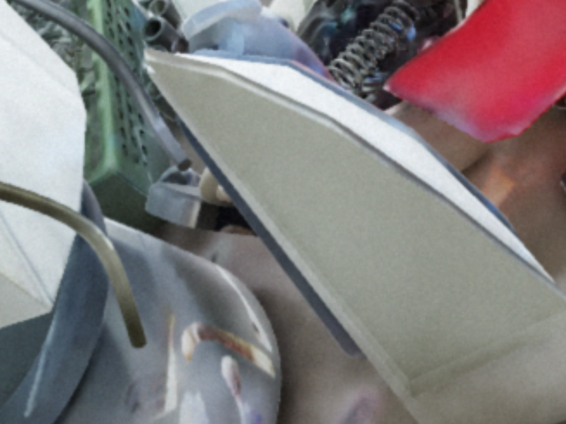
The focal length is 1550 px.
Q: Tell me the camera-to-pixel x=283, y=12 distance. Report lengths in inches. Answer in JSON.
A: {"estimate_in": 30.0}
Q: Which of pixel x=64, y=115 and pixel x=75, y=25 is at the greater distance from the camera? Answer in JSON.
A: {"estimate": "pixel x=64, y=115"}
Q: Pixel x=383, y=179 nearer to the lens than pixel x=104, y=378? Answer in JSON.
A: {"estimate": true}
